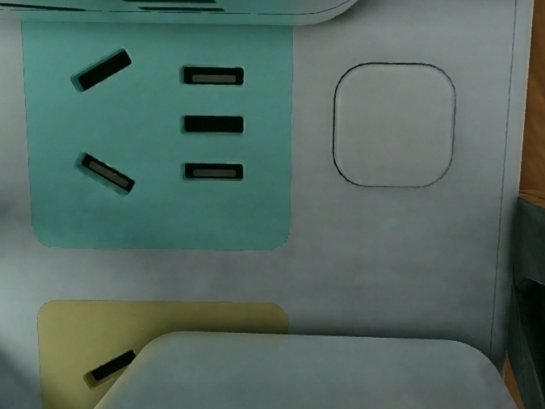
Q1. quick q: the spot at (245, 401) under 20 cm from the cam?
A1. yes

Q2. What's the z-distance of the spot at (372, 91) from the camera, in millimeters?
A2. 77

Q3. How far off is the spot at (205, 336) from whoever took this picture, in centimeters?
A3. 8.2

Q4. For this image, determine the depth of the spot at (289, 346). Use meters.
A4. 0.078

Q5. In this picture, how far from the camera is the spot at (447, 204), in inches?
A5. 3.2

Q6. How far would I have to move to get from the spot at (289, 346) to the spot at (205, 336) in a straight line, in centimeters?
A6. 1.2

